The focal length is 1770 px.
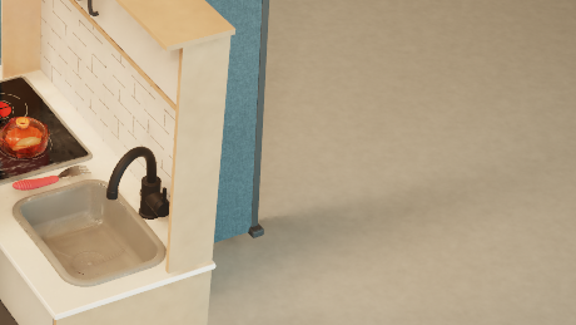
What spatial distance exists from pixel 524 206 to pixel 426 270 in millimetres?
359

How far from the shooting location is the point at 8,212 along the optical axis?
284.3 cm

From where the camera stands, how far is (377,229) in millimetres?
4019

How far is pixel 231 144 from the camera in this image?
3.799 m

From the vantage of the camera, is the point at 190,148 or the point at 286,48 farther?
the point at 286,48

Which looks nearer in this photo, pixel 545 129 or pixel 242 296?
pixel 242 296

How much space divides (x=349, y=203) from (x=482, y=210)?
1.013ft

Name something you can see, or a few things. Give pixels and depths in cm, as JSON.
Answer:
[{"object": "translucent cookware", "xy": [26, 126], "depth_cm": 295.5}, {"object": "red handled fork", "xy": [25, 185], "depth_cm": 288.2}]

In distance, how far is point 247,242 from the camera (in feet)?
12.909

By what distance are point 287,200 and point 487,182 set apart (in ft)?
1.612

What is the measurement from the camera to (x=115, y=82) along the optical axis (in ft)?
9.593

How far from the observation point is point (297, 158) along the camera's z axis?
4213 millimetres

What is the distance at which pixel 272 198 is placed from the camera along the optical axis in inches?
160.43

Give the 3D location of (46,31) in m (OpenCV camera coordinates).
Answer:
(-0.426, -0.230, 3.119)

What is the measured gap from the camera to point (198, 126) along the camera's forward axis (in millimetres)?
2616

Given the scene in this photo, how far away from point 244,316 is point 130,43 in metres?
1.168

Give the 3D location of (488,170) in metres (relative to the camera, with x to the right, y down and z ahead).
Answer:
(0.479, 0.018, 4.246)

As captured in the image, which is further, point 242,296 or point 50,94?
point 242,296
